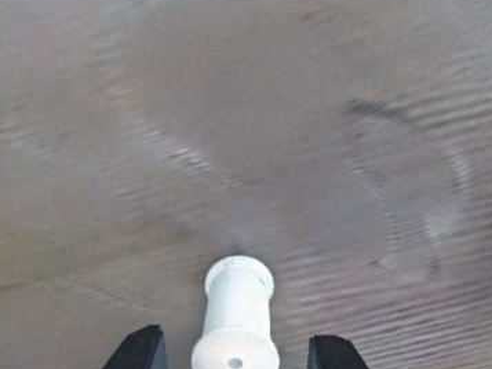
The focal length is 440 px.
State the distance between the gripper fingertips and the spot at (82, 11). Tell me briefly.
About 12.8 cm from the spot at (82, 11).

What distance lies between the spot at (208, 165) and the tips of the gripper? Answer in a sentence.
It's 7.2 cm.

